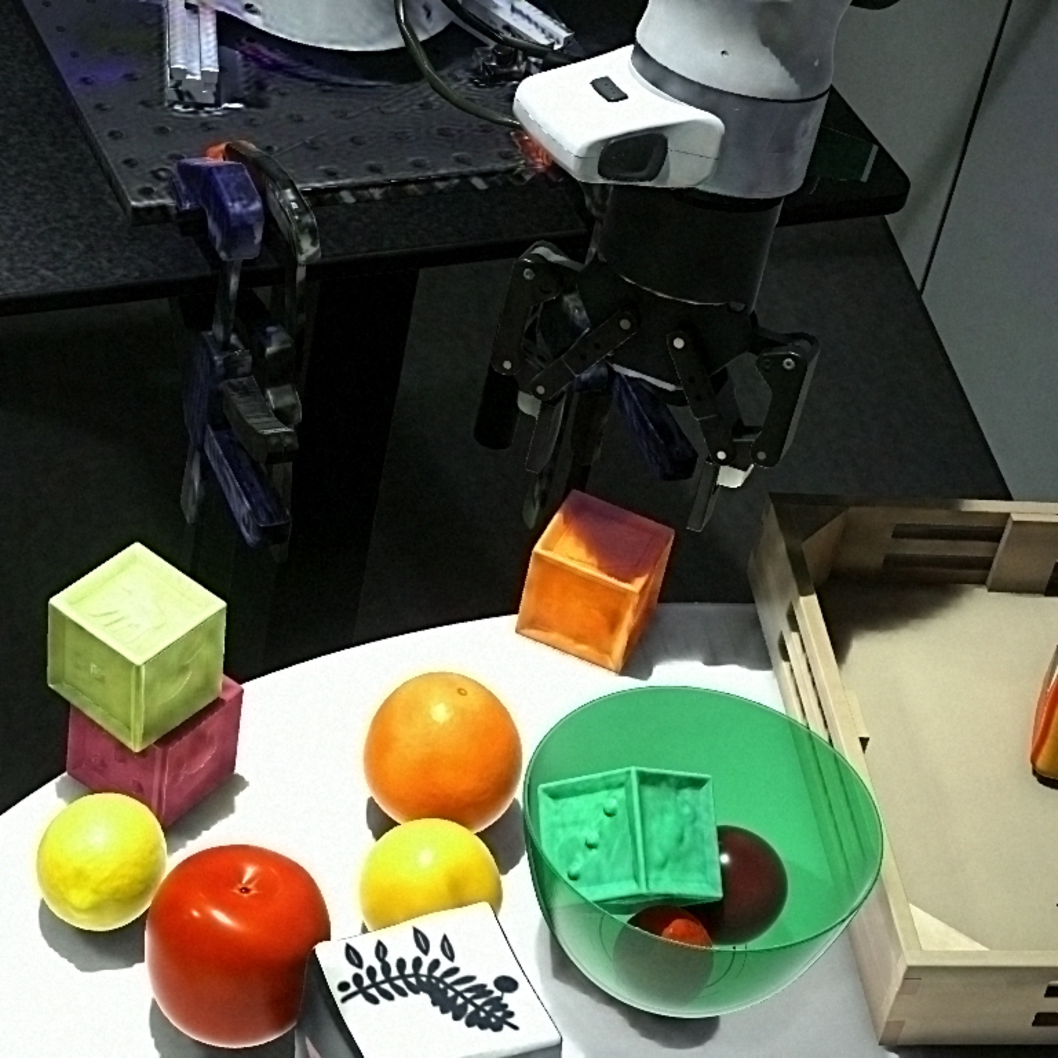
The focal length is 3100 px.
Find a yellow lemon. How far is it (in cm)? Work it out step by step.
Position in the image: (117, 853)
Edges: (101, 793), (101, 930)
Size in the image = 930 - 793 = 137 px
Real size ≈ 5.7 cm
Distance = focal length * real size / size in the image = 3100 * 5.7 / 137 = 129.0 cm
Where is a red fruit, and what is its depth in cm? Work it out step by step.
Position in the image: (243, 987)
Edges: (192, 1037), (269, 849)
Size in the image = sqrt((269 - 192)^2 + (1037 - 849)^2) = 203 px
Real size ≈ 8.0 cm
Distance = focal length * real size / size in the image = 3100 * 8.0 / 203 = 122.2 cm
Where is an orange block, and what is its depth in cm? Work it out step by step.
Position in the image: (586, 540)
Edges: (564, 652), (622, 508)
Size in the image = sqrt((622 - 564)^2 + (652 - 508)^2) = 155 px
Real size ≈ 7.4 cm
Distance = focal length * real size / size in the image = 3100 * 7.4 / 155 = 148.0 cm
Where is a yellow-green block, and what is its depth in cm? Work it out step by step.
Position in the image: (167, 663)
Edges: (65, 589), (210, 701)
Size in the image = sqrt((210 - 65)^2 + (701 - 589)^2) = 183 px
Real size ≈ 8.2 cm
Distance = focal length * real size / size in the image = 3100 * 8.2 / 183 = 138.9 cm
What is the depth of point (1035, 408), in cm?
277.7
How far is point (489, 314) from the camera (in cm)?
293.0
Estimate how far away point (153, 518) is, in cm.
263.1
